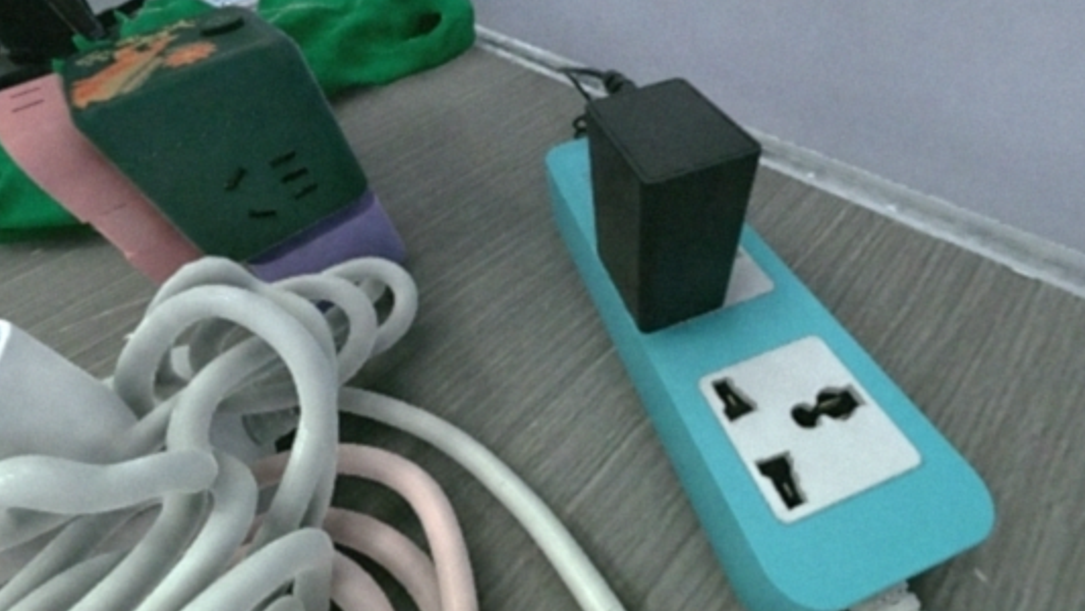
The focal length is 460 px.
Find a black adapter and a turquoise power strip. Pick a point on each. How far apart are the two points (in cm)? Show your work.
Black adapter: at (697, 192), depth ≈ 9.0 cm
Turquoise power strip: at (892, 502), depth ≈ 9.1 cm
Gap in the image plane ≈ 7.2 cm
Depth gap = 9.1 − 9.0 = 0.1 cm
Total distance = √(gap in the image plane² + depth gap²) = √(7.2² + 0.1²) = 7.2 cm
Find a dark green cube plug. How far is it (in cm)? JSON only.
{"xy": [198, 127], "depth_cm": 12.6}
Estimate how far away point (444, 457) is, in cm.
13.8
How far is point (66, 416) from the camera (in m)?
0.091
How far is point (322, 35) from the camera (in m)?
0.297
